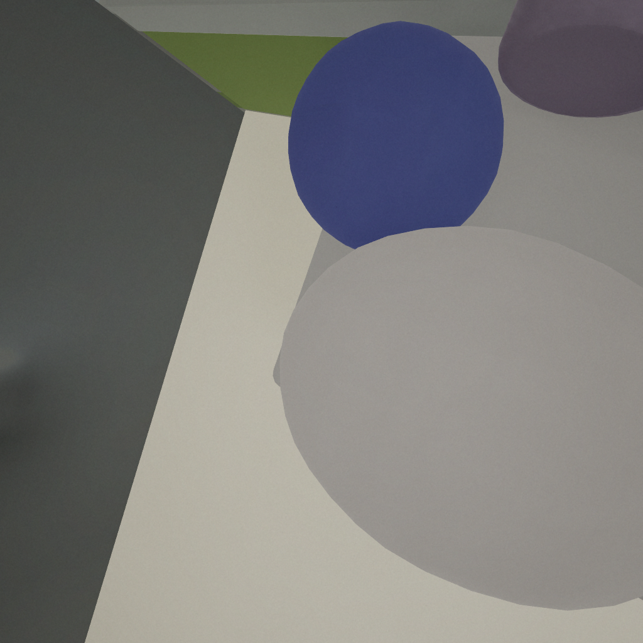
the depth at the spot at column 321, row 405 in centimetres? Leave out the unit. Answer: 12.4
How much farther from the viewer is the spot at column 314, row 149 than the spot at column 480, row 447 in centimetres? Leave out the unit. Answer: 4.9
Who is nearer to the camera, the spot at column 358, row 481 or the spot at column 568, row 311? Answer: spot at column 568, row 311
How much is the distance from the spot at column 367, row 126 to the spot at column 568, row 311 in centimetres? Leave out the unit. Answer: 8.4
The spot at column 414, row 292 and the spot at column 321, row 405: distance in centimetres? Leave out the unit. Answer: 4.6
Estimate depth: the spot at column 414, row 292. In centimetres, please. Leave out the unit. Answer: 11.1
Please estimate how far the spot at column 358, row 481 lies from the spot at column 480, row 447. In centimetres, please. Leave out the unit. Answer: 3.9
